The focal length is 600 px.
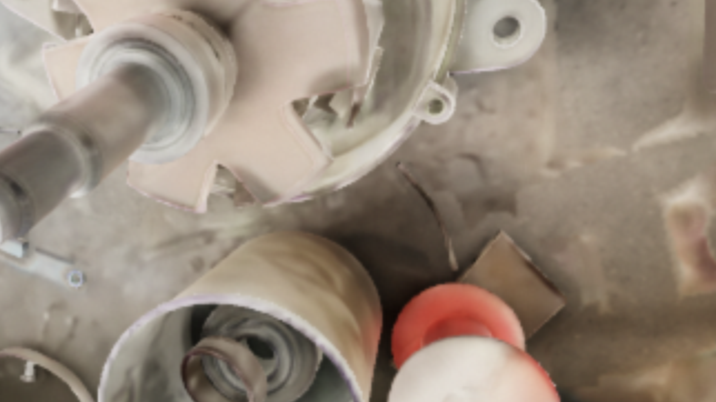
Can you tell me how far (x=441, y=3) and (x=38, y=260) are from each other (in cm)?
22.8

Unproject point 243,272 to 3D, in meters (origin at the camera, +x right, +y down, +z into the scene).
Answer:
(-0.041, 0.025, 0.206)

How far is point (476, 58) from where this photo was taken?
21.3cm

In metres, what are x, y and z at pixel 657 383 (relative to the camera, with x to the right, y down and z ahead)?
(0.120, 0.077, 0.275)

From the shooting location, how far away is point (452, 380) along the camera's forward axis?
0.678 ft

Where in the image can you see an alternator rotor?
[263,14]

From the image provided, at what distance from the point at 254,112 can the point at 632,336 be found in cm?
19.2

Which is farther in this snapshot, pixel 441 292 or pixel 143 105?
pixel 441 292

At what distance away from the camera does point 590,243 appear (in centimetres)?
26.8

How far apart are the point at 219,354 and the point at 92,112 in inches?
5.31

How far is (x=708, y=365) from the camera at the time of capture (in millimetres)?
272

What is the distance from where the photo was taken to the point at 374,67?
19.7 cm

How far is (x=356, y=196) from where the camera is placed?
272 millimetres

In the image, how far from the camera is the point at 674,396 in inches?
10.83

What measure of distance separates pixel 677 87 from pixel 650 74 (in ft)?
0.035

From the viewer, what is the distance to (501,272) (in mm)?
267

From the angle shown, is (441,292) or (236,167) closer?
(236,167)
